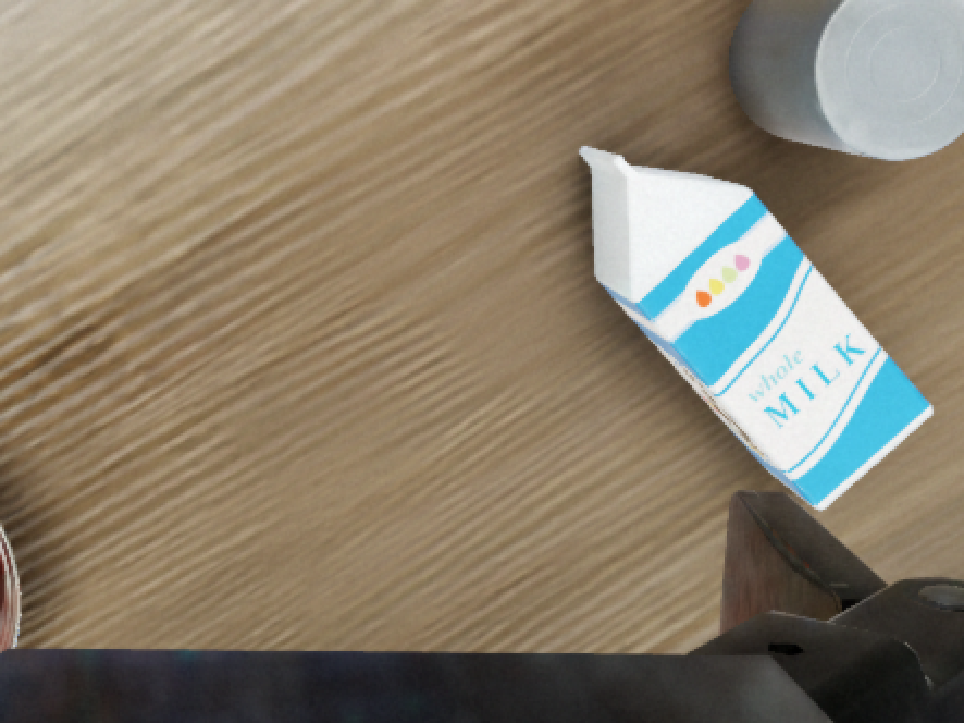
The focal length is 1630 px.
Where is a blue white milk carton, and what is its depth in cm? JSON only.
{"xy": [804, 340], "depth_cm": 41.0}
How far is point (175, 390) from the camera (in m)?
0.442
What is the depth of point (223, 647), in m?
0.460
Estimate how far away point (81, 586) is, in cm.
45.3
